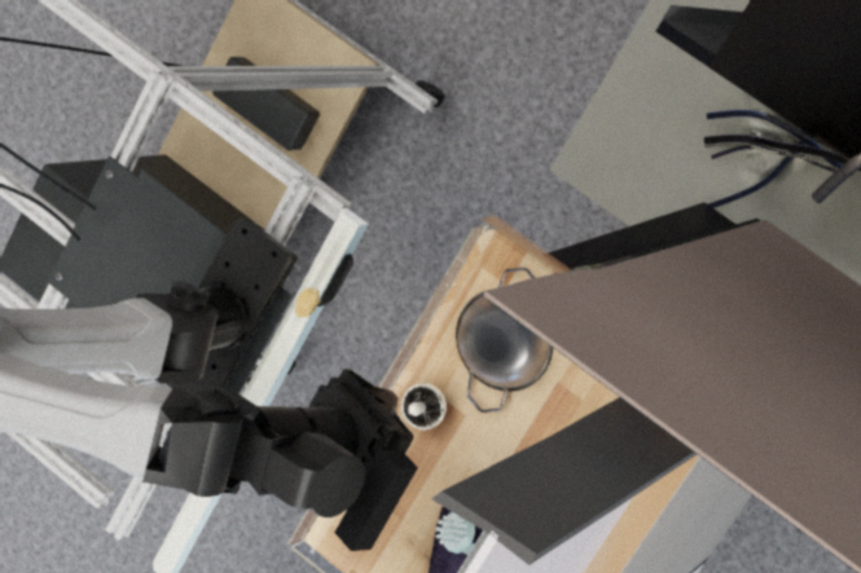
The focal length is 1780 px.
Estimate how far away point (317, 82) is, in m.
2.133
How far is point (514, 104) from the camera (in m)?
2.306
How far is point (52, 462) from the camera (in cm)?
198.0
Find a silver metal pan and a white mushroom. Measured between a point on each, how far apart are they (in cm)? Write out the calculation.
Silver metal pan: at (515, 353), depth ≈ 166.9 cm
White mushroom: at (421, 405), depth ≈ 171.2 cm
Gap across the image ≈ 10.3 cm
Depth gap = 171.2 - 166.9 = 4.3 cm
Total distance = √(gap across the image² + depth gap²) = √(10.3² + 4.3²) = 11.2 cm
